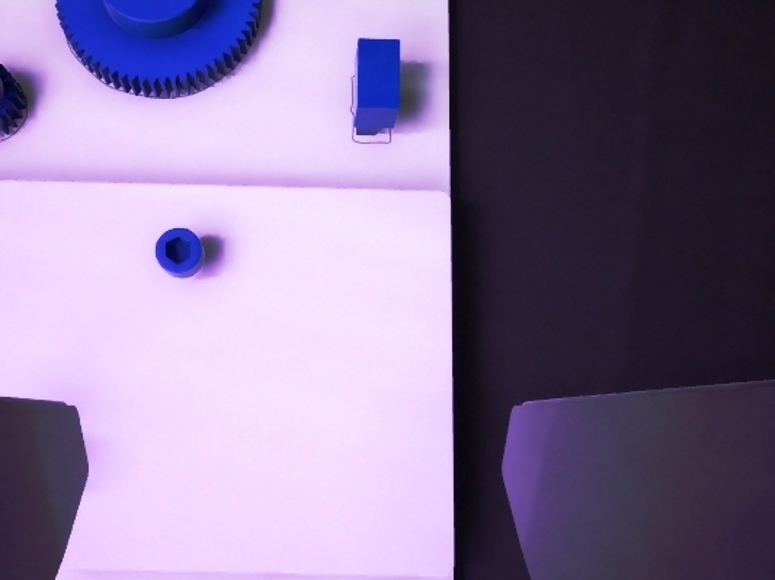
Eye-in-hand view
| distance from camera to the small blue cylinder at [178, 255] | 226 mm. |
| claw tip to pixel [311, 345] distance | 124 mm. |
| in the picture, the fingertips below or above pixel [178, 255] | Below. |
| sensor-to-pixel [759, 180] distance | 264 mm. |
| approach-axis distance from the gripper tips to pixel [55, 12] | 188 mm. |
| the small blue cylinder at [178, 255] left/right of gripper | Left. |
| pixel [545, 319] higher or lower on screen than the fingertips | Higher. |
